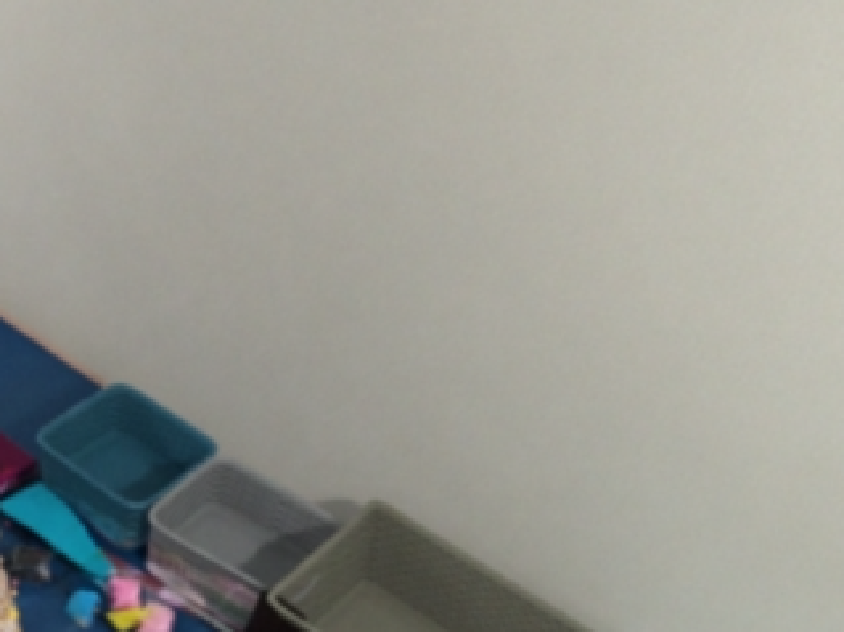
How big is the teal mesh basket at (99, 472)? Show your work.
True size: about 21.6 cm
Edges: (74, 511), (158, 403)
Size in the image = sqrt((158 - 74)^2 + (511 - 403)^2) = 137 px
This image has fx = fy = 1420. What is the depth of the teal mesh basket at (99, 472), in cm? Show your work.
Depth = focal length * true size / size in the image = 1420 * 21.6 / 137 = 223.9 cm
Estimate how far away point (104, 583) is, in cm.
206.3
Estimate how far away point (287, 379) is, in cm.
218.3
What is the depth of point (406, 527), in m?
2.086
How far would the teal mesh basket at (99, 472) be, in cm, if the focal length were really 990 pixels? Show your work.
Depth = focal length * true size / size in the image = 990 * 21.6 / 137 = 156.1 cm
